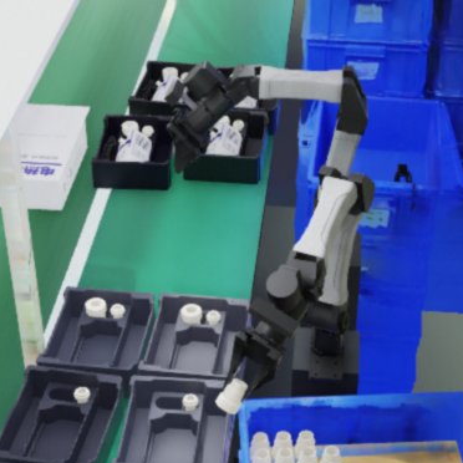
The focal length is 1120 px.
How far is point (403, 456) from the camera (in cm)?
230.4
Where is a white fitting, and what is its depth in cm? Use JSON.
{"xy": [229, 402], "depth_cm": 202.4}
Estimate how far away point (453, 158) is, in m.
3.34
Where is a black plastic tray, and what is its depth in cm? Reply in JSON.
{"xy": [50, 401], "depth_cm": 221.6}
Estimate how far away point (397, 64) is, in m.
3.19
